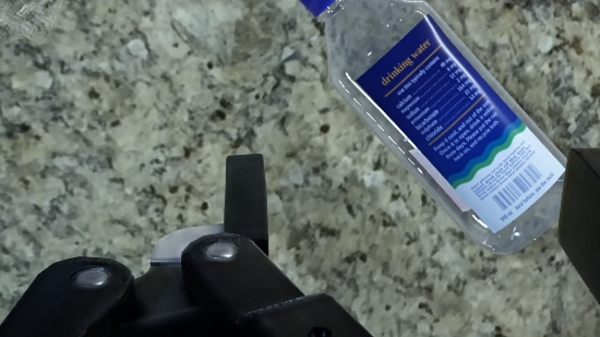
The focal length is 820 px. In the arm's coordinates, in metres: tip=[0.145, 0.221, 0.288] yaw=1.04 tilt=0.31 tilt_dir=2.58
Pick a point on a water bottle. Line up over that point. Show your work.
Water bottle: pixel (421, 77)
Spot straight below the gripper: (308, 122)
Gap right in the picture ~ 0.051 m
Gap up in the picture ~ 0.023 m
Picture right, in the arm's axes = (cos(yaw), sin(yaw)) = (cos(1.04), sin(1.04)) = (0.506, 0.862)
Picture up, in the arm's axes = (-sin(yaw), cos(yaw)) = (-0.862, 0.506)
Move = gap right * picture right + gap up * picture up = 0.051 * (0.506, 0.862) + 0.023 * (-0.862, 0.506) = (0.006, 0.056) m
Goal = tip + move = (0.145, 0.221) + (0.006, 0.056) = (0.151, 0.277) m
Length of the move = sqrt(0.006**2 + 0.056**2) = 0.056 m
Lined up before moving (within 0.02 m)? 0.056 >= 0.02, so no
